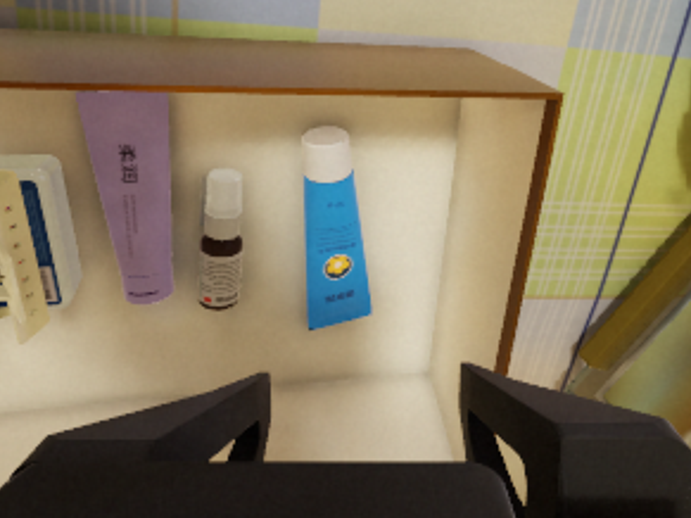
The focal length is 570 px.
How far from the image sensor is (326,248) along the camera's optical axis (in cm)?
35.3

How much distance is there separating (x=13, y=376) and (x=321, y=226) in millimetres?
225

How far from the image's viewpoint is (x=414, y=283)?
0.40m

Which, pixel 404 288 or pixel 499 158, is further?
pixel 404 288

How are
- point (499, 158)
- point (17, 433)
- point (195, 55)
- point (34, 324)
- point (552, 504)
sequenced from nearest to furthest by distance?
point (552, 504)
point (195, 55)
point (499, 158)
point (34, 324)
point (17, 433)

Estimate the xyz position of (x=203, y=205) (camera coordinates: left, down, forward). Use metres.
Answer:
(0.083, -0.033, 0.340)

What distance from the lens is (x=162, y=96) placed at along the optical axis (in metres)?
0.30

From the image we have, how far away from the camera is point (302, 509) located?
81mm

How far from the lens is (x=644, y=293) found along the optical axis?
1.338ft

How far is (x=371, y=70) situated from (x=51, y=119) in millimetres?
183

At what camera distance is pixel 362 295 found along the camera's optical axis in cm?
39.1

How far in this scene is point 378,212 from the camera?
0.37 meters

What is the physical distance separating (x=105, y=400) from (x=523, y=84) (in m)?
0.34

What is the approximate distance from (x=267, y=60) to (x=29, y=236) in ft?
0.51

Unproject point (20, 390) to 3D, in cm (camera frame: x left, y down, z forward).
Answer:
(21.0, 8.2, 40.0)

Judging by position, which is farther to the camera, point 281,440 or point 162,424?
point 281,440

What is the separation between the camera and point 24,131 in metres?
0.31
